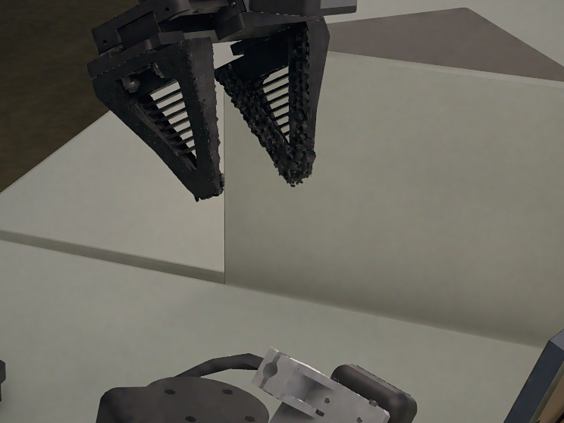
Can you tell how far the spot at pixel 471,344 is from the camera? A rough figure will do. Write numbers in words.
Answer: One hundred forty-seven centimetres
Can you tell how far the spot at pixel 96,173 is from the camera? A rough figure will do. Write numbers in words.
Answer: One hundred seventy-six centimetres
Can you tell how far the spot at pixel 164,193 is from the camera? A rough figure will do. Write numbers in words.
Answer: One hundred seventy-two centimetres
Can you tell how far the spot at pixel 269,398 is from the camera? A rough figure will do. Write numbers in words.
Answer: One hundred forty centimetres
Can you tell how far the spot at pixel 410,326 is from the camera? A rough figure will do. Write numbers in words.
Answer: One hundred fifty centimetres
Can you tell how far the spot at pixel 242,399 is from the camera? A rough figure will do. Write numbers in words.
Answer: Eighty-nine centimetres
What distance separates the spot at pixel 555,101 from the camera? A rough figure will do. Write numbers in words.
Answer: One hundred thirty-nine centimetres
